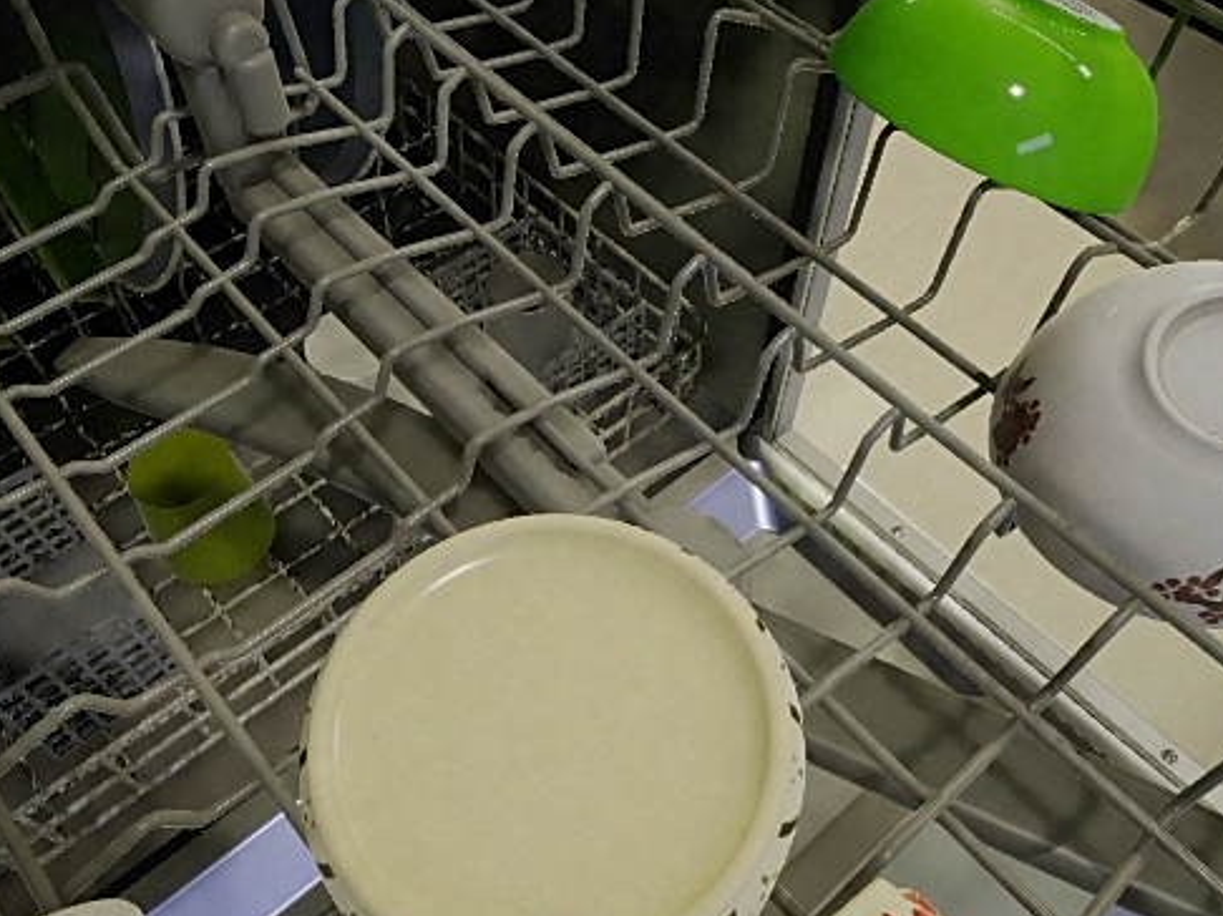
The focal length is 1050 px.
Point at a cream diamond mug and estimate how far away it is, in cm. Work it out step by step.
Position in the image: (534, 841)
Opposite edges: (324, 660), (774, 885)
Apparent size = √((774 - 324)² + (885 - 660)²) = 503 px
True size ≈ 7.5 cm
Depth = focal length × true size / apparent size = 1050 × 7.5 / 503 = 15.7 cm
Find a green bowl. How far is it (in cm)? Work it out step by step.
Position in the image: (980, 69)
Opposite edges: (863, 5), (1154, 150)
Apparent size = √((1154 - 863)² + (150 - 5)²) = 325 px
True size ≈ 9.7 cm
Depth = focal length × true size / apparent size = 1050 × 9.7 / 325 = 31.3 cm
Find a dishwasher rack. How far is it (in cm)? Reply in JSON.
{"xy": [137, 786], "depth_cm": 56.1}
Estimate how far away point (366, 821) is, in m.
0.155
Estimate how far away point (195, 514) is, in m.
0.592
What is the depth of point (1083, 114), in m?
0.295
